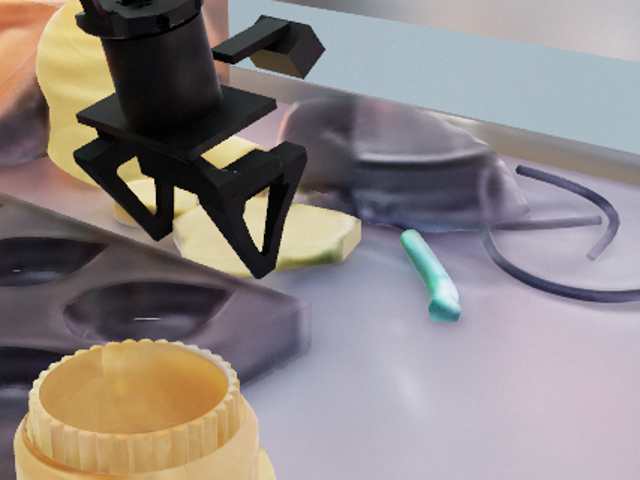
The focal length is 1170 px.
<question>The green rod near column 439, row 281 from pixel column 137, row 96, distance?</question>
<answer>198 millimetres</answer>
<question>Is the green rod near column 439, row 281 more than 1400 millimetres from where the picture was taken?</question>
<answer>no</answer>
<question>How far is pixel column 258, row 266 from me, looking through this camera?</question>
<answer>676 millimetres</answer>
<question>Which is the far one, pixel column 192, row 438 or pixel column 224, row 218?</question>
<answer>pixel column 224, row 218</answer>
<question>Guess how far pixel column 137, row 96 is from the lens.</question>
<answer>631 millimetres</answer>
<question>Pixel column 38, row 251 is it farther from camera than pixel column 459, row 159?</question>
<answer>no</answer>
